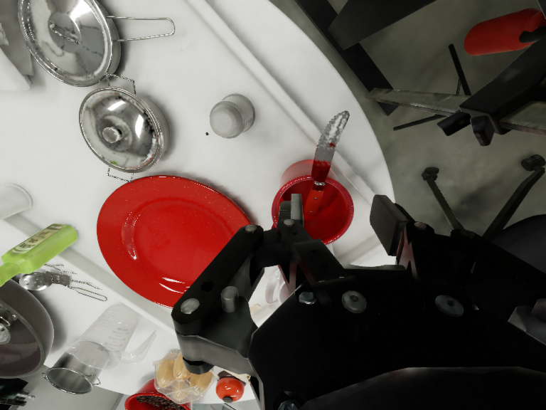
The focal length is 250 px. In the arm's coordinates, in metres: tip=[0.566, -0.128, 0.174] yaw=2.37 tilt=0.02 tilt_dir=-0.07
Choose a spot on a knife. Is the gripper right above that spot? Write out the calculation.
Knife: pixel (333, 130)
Going straight down, the gripper lands at: (322, 168)
Gap right in the image ~ 0.001 m
Gap up in the image ~ 0.042 m
Image right, in the arm's axes = (cos(yaw), sin(yaw)) = (cos(2.37), sin(2.37)) = (-0.717, 0.697)
Image up, in the arm's axes = (-sin(yaw), cos(yaw)) = (-0.697, -0.717)
Move = gap right * image right + gap up * image up = 0.001 * (-0.717, 0.697) + 0.042 * (-0.697, -0.717) = (-0.030, -0.029) m
Target = tip + move = (0.566, -0.128) + (-0.030, -0.029) = (0.536, -0.157) m
Length of the move = sqrt((-0.030)**2 + (-0.029)**2) = 0.042 m
Lined up (within 0.02 m)? 0.042 >= 0.02, so no
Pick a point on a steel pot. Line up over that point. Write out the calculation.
Steel pot: pixel (159, 116)
Going straight down, the gripper lands at: (322, 168)
Gap right in the image ~ -0.189 m
Gap up in the image ~ 0.038 m
Image right, in the arm's axes = (cos(yaw), sin(yaw)) = (cos(2.37), sin(2.37)) = (-0.717, 0.697)
Image up, in the arm's axes = (-sin(yaw), cos(yaw)) = (-0.697, -0.717)
Move = gap right * image right + gap up * image up = -0.189 * (-0.717, 0.697) + 0.038 * (-0.697, -0.717) = (0.109, -0.159) m
Target = tip + move = (0.566, -0.128) + (0.109, -0.159) = (0.675, -0.287) m
Length of the move = sqrt(0.109**2 + (-0.159)**2) = 0.193 m
Lined up before the move (within 0.02 m)? 0.193 >= 0.02, so no
